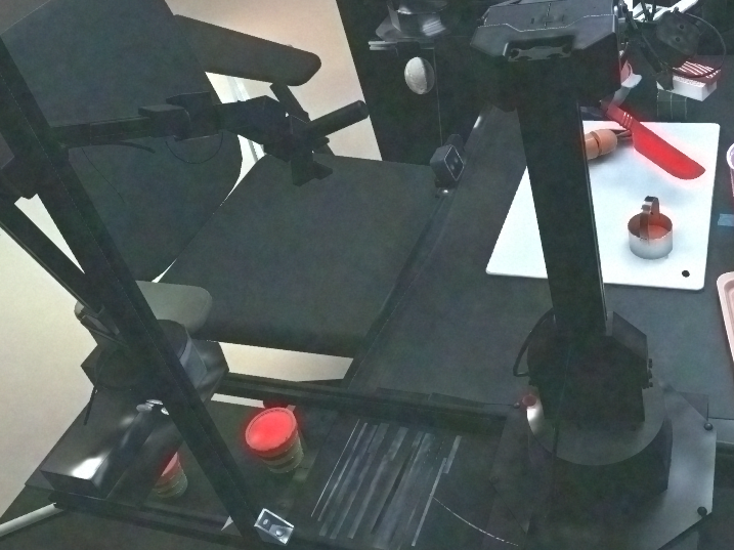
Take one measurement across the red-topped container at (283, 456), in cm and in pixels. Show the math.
Actual size ≈ 6.0 cm
Opposite edges: (261, 458), (296, 425)
Size in the image = √((296 − 261)² + (458 − 425)²) = 48 px
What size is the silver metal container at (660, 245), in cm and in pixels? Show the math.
Actual size ≈ 8.2 cm
Opposite edges: (650, 196), (650, 259)
Size in the image = 259 − 196 = 63 px
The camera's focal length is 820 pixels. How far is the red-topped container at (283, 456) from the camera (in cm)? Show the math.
Distance = focal length × actual size ÷ size in the image = 820 × 6.0 ÷ 48 = 102.5 cm
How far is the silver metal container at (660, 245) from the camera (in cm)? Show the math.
Distance = focal length × actual size ÷ size in the image = 820 × 8.2 ÷ 63 = 106.7 cm
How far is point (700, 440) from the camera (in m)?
0.768
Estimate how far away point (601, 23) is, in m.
0.527
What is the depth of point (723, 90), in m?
1.329
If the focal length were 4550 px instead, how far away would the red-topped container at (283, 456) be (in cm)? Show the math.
Distance = focal length × actual size ÷ size in the image = 4550 × 6.0 ÷ 48 = 568.8 cm
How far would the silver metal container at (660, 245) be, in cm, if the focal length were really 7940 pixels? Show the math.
Distance = focal length × actual size ÷ size in the image = 7940 × 8.2 ÷ 63 = 1033.5 cm
